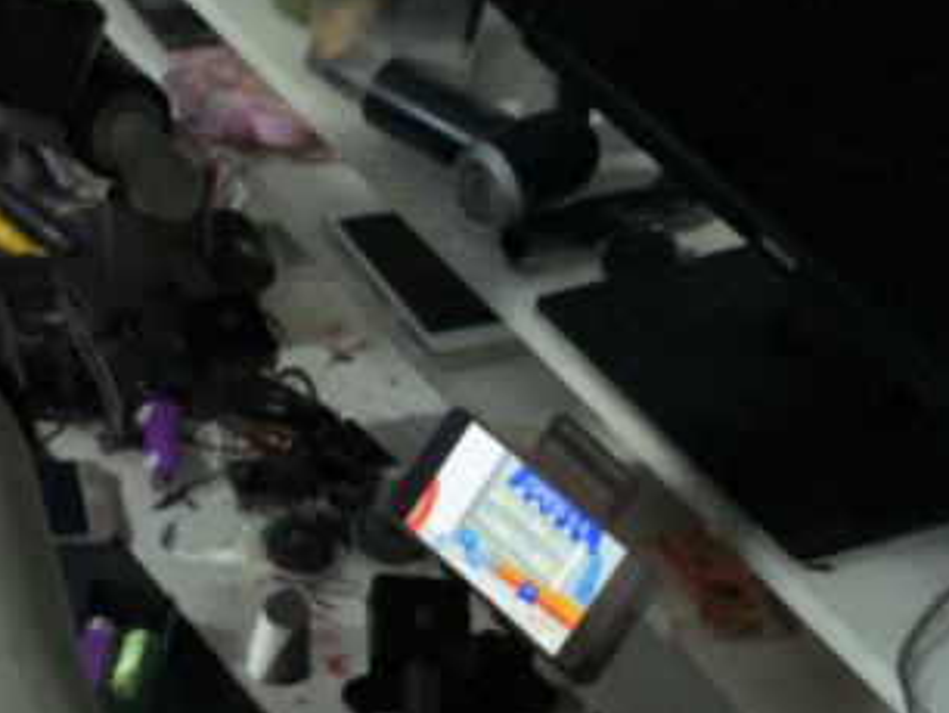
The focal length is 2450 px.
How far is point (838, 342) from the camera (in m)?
1.252
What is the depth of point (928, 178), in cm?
109.0
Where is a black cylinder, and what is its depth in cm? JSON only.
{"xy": [482, 168], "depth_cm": 132.2}
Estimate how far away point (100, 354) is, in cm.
133.5
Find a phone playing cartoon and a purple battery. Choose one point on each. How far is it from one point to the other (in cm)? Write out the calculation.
Phone playing cartoon: at (479, 522), depth ≈ 132.5 cm
Purple battery: at (172, 475), depth ≈ 147.2 cm
Difference in the image plane ≈ 17.0 cm
Depth difference = 147.2 − 132.5 = 14.7 cm
Straight-line distance = √(difference in the image plane² + depth difference²) = √(17.0² + 14.7²) = 22.5 cm
